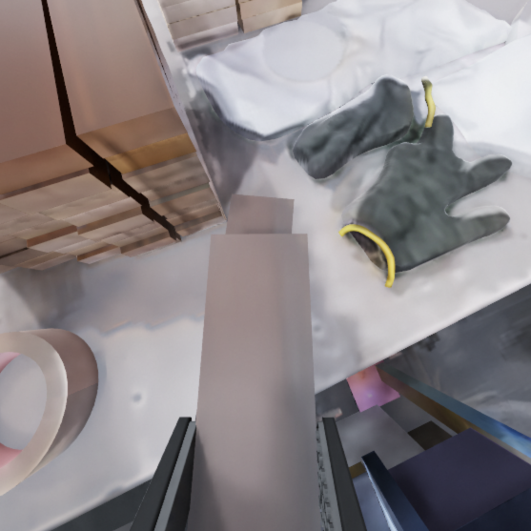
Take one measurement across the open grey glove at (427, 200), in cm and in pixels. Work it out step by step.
Actual size ≈ 12.6 cm
Endpoints: (387, 153), (466, 244)
Size in the image = √((466 − 387)² + (244 − 153)²) = 121 px
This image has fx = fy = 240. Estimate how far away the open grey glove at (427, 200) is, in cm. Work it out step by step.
Distance = focal length × actual size / size in the image = 240 × 12.6 / 121 = 25.0 cm
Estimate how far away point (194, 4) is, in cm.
29.1
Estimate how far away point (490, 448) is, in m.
0.192
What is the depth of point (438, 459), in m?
0.200
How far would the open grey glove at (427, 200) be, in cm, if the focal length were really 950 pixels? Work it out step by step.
Distance = focal length × actual size / size in the image = 950 × 12.6 / 121 = 98.9 cm
